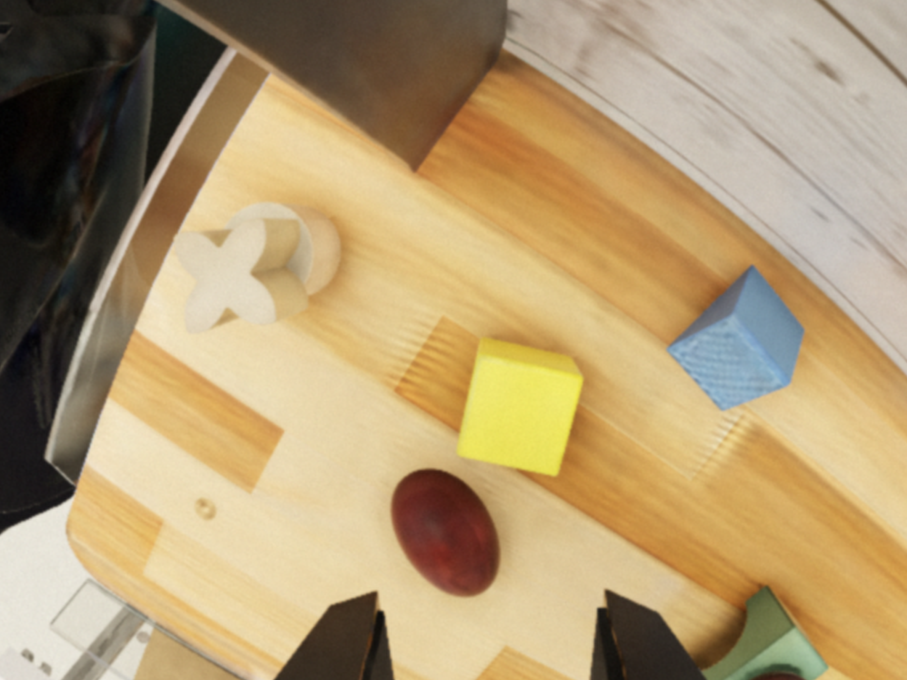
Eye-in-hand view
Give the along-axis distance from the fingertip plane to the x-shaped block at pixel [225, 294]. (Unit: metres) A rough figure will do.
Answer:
Roughly 0.04 metres ahead of the tips.
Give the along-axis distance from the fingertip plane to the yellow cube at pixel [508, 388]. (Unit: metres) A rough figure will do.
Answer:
Roughly 0.07 metres ahead of the tips.
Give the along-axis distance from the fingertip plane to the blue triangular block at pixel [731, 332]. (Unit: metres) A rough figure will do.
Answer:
Roughly 0.08 metres ahead of the tips.
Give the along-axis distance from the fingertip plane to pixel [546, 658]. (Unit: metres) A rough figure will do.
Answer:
Roughly 0.09 metres ahead of the tips.
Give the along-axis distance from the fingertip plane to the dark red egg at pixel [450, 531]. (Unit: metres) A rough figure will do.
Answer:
Roughly 0.08 metres ahead of the tips.
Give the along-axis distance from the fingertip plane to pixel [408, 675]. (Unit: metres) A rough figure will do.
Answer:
Roughly 0.08 metres ahead of the tips.
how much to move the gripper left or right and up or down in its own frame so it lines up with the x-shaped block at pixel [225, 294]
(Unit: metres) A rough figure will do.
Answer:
Go 0.06 metres to the left and 0.06 metres up.
